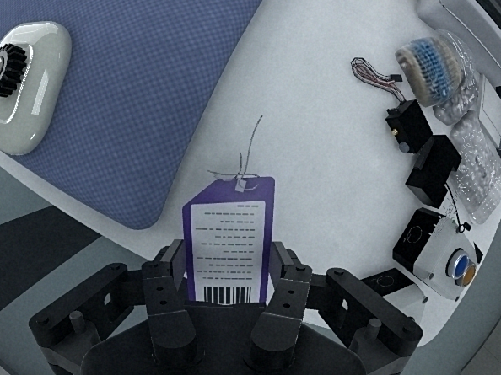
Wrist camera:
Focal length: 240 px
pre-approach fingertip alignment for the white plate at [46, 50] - Left 6.5 in and up 6.8 in
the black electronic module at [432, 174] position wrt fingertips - Right 8.1 in, up 2.2 in and forward 1.5 in
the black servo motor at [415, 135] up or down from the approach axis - Up
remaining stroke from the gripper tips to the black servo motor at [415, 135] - 1.7 in
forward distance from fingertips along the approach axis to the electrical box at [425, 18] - 2.3 in
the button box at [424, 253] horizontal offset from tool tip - Right 7.7 in
